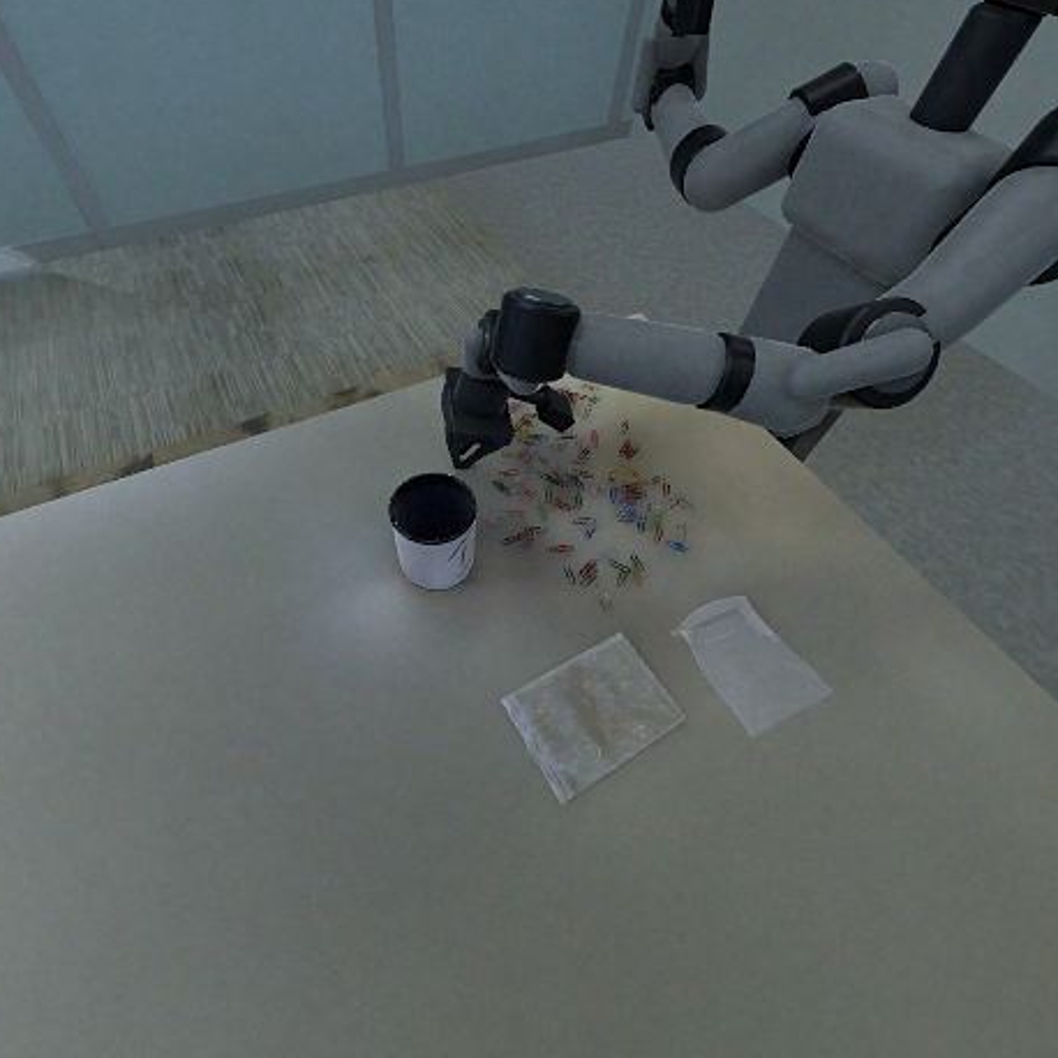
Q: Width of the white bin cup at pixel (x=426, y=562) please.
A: 77 millimetres
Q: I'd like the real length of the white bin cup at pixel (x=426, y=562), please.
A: 123 millimetres
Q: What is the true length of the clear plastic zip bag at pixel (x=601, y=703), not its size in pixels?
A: 142 millimetres
